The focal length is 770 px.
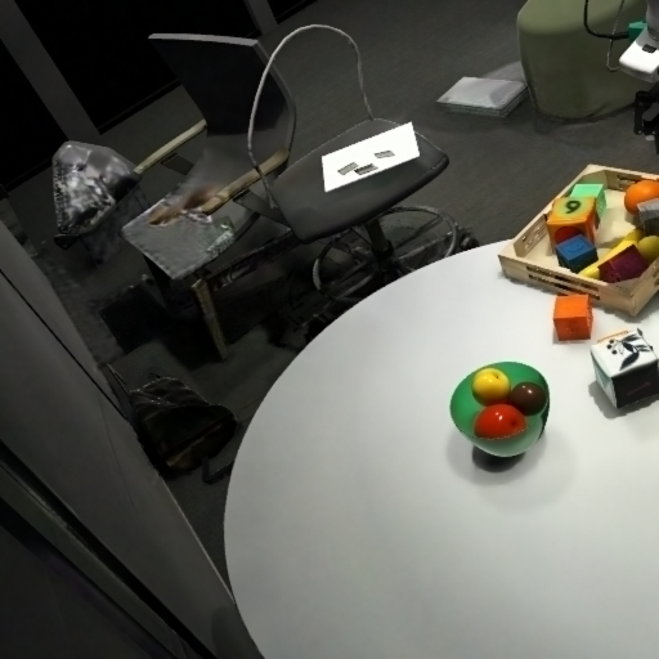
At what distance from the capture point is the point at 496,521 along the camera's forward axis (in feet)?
3.65

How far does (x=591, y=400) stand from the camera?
120.5cm

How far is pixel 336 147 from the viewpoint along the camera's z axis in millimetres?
2470

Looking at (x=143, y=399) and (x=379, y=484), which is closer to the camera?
(x=379, y=484)

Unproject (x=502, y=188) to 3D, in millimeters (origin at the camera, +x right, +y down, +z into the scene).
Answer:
(683, -556, 3052)

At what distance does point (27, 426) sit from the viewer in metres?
1.19

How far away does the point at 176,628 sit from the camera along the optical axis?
127.6cm

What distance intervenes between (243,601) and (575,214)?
88.7 centimetres

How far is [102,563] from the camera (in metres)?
1.12

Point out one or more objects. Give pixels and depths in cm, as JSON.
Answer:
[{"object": "yellow toy peach", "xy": [493, 386], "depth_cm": 117.5}, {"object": "office chair", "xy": [313, 206], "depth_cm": 226.0}, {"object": "armchair", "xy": [215, 222], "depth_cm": 290.7}, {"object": "card", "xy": [375, 161], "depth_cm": 230.8}, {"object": "dark brown plum", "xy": [533, 403], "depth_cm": 115.2}]

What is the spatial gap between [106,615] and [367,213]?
1.40 meters

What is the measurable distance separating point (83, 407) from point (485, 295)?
1078mm

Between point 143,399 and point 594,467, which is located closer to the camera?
point 594,467

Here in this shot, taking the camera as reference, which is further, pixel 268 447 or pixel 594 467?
pixel 268 447

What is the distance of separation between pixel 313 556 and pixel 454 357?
438 millimetres

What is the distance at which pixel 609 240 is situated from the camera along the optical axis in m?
1.45

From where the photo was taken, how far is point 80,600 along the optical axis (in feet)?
3.27

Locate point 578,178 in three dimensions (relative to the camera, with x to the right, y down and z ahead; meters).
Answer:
(0.498, -0.302, 1.547)
